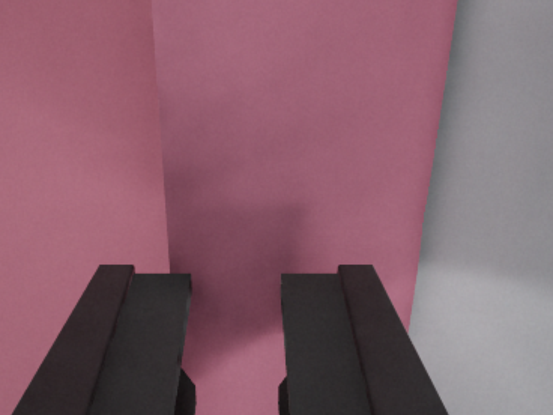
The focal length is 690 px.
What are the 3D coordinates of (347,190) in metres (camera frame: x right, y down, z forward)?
(0.011, -0.003, 0.106)

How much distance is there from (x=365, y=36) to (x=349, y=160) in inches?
0.73

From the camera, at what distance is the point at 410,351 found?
0.243 feet

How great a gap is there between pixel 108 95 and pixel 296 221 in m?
0.061

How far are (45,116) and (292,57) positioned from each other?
86mm

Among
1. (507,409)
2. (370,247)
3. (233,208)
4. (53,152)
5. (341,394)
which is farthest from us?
(53,152)

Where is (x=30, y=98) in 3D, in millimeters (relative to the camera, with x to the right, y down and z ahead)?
(-55, -24, 153)

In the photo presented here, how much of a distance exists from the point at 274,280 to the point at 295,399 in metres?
0.038

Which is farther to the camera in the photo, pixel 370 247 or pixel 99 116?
pixel 99 116

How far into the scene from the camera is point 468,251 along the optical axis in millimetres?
124

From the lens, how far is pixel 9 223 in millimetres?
182

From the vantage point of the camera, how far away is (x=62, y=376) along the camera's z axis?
6.9 cm

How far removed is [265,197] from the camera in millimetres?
95

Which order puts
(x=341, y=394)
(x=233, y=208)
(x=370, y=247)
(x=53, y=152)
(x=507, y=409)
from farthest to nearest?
(x=53, y=152), (x=507, y=409), (x=370, y=247), (x=233, y=208), (x=341, y=394)

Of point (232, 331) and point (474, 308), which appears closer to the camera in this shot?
point (232, 331)

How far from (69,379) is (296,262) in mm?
46

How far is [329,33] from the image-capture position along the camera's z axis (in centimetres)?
8.8

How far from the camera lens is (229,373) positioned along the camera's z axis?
0.107 m

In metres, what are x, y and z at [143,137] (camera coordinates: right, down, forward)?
(-0.028, -0.015, 0.144)

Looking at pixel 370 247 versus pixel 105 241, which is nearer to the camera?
pixel 370 247

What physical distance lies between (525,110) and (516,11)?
0.050ft

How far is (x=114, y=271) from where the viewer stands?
8.9 centimetres

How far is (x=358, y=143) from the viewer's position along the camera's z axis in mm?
102
